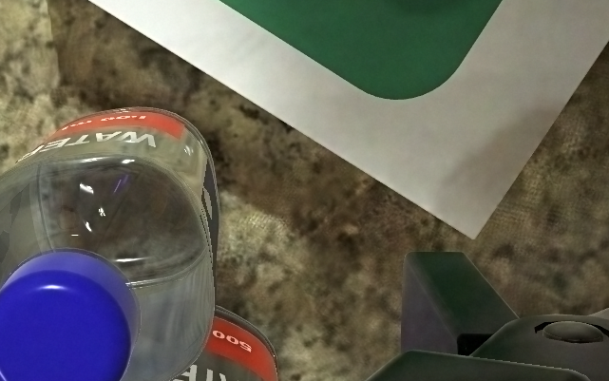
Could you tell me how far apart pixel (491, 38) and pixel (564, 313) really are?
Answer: 13.0cm
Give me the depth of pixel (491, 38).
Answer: 33.2cm
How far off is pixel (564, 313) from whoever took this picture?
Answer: 41.8cm
